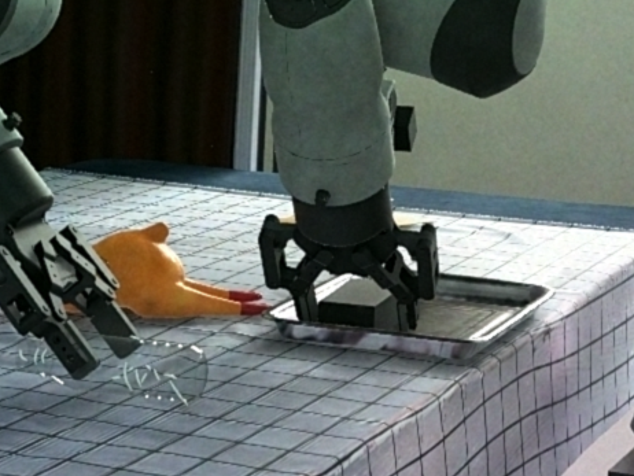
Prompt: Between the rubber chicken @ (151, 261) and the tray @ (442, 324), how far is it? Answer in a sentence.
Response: The direct distance between the tray @ (442, 324) and the rubber chicken @ (151, 261) works out to 0.25 m.

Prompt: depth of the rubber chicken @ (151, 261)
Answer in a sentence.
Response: Measured from the camera, the rubber chicken @ (151, 261) is 1.89 m away.

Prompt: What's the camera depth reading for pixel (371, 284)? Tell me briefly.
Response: The scene depth at pixel (371, 284) is 1.91 m.

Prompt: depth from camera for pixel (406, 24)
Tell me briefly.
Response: The scene depth at pixel (406, 24) is 1.68 m.

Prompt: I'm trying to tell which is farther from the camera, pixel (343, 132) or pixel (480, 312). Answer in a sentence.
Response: Of the two, pixel (343, 132) and pixel (480, 312), the farther is pixel (480, 312).

